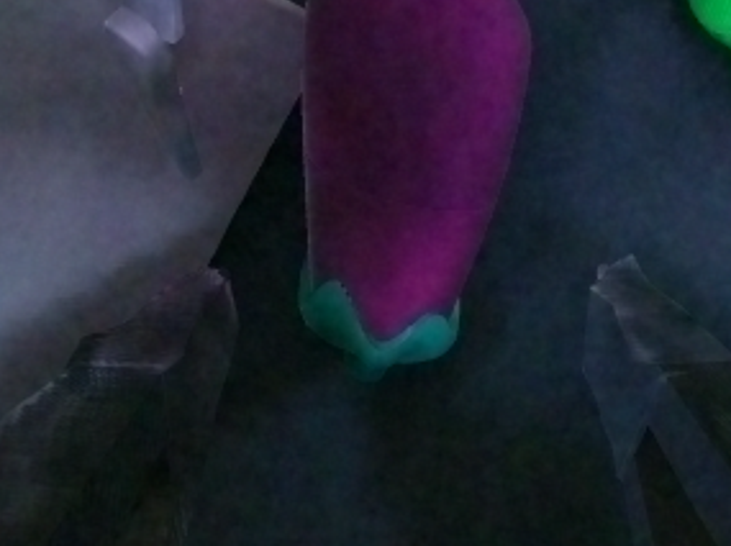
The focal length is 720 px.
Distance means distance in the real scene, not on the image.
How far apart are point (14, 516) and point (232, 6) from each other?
0.240 ft

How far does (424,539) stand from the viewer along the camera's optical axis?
0.479 ft

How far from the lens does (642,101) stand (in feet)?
0.39

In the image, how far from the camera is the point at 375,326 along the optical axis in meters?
0.12

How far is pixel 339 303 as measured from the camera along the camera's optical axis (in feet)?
0.38

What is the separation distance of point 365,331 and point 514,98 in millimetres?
43

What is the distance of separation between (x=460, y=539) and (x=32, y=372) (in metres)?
0.09

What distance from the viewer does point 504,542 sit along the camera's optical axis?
140 mm

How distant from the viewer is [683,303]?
0.400 ft

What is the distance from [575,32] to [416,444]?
8.6 cm

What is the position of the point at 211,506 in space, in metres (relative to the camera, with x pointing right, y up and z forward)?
(-0.037, -0.055, 0.163)

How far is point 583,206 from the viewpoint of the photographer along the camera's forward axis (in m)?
0.13

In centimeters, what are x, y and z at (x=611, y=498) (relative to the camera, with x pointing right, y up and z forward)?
(4.8, -4.4, 13.1)

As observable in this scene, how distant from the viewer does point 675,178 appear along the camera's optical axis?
0.12 metres

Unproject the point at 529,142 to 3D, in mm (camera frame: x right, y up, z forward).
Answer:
(30, 24, 127)

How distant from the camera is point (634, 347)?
86mm

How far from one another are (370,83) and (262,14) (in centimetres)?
2.2
